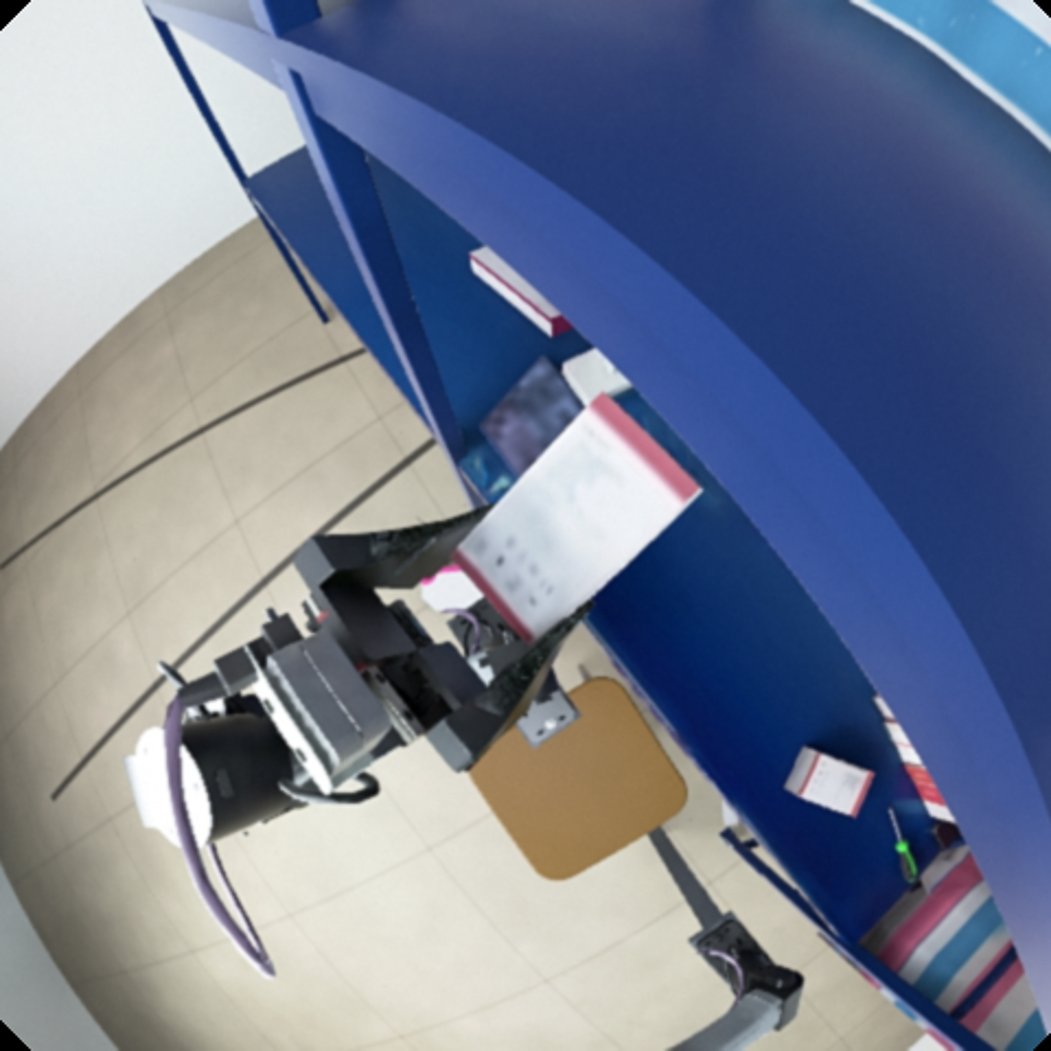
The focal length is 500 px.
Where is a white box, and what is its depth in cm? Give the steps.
Position in the image: (546, 559)
Edges: (490, 602), (654, 439)
Size in pixels = √((654 - 490)² + (602 - 439)²) = 231 px
Actual size ≈ 12.2 cm
Distance from the camera = focal length · actual size / size in pixels = 500 · 12.2 / 231 = 26.4 cm
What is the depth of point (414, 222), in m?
0.872
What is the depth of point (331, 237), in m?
0.872
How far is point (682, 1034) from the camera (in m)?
1.013
